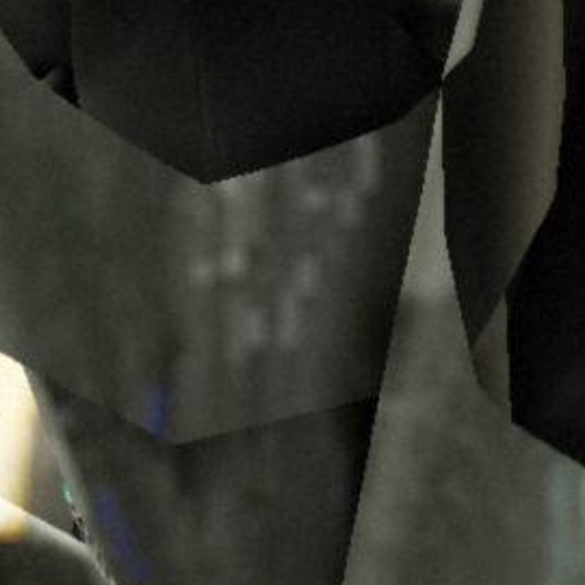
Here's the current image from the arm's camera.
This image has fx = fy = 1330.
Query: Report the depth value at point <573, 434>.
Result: 1.2 inches.
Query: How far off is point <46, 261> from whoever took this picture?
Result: 0.8 inches.
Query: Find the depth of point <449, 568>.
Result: 0.8 inches.
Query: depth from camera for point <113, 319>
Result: 0.8 inches.
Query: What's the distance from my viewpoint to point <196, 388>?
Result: 0.8 inches.
